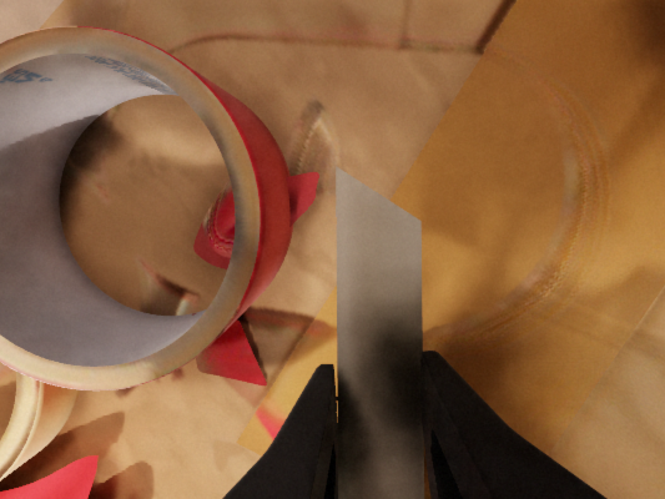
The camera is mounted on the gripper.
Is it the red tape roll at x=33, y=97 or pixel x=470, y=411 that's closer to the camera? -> pixel x=470, y=411
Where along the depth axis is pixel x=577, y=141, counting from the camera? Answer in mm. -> roughly 169 millimetres
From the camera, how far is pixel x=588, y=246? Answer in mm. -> roughly 172 millimetres
